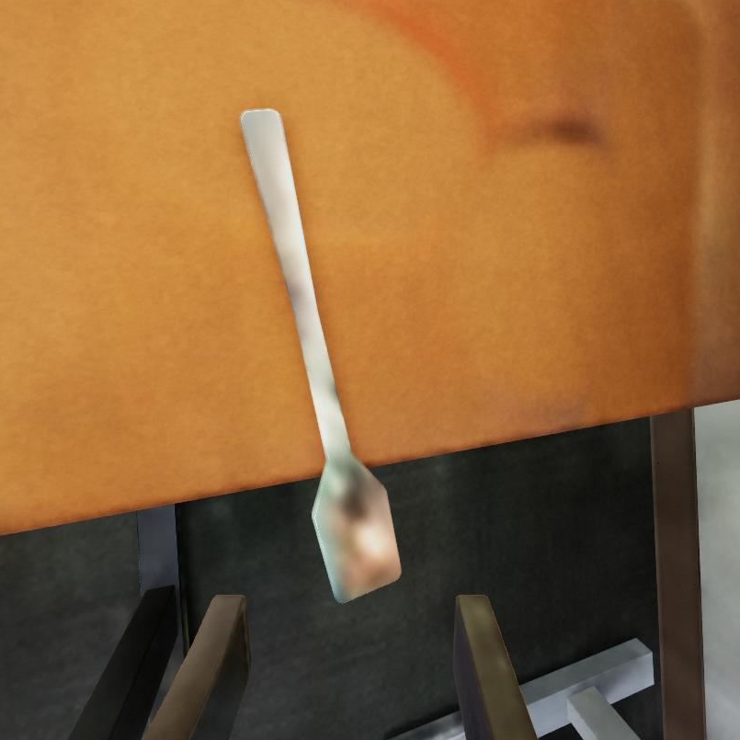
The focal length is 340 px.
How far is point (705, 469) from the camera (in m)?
0.767
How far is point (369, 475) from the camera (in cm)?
10.4
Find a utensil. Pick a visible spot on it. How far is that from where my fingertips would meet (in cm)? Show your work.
Where the fingertips would meet: pixel (352, 615), depth ≈ 8.5 cm
Utensil: pixel (347, 506), depth ≈ 10.3 cm
Ahead = object depth − fingertip depth = 10.3 − 8.5 = 1.8 cm
Right of the fingertips ≈ -0.3 cm
Down from the fingertips ≈ -1.9 cm
Total distance = √(ahead² + right² + down²) = √(1.8² + (-0.3)² + (-1.9)²) = 2.6 cm
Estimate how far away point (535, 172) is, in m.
0.121
